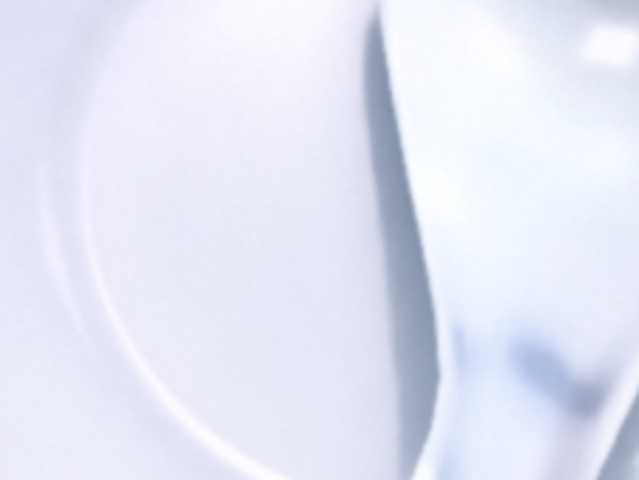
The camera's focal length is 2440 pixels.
| 3D distance between the ladle located at (566, 21) and pixel (458, 245) (mm) | 38 |
| pixel (291, 251) ↔ pixel (319, 137) distance (mm) | 14 |
| the ladle located at (566, 21) distance to camera (mm) | 281 |
| pixel (390, 183) → pixel (1, 46) length (mm) | 47 |
